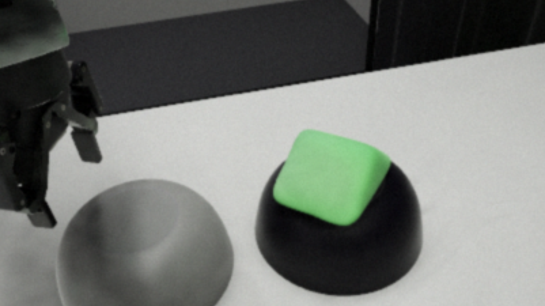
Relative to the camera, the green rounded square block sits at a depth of 398 mm.
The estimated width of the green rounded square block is 81 mm.
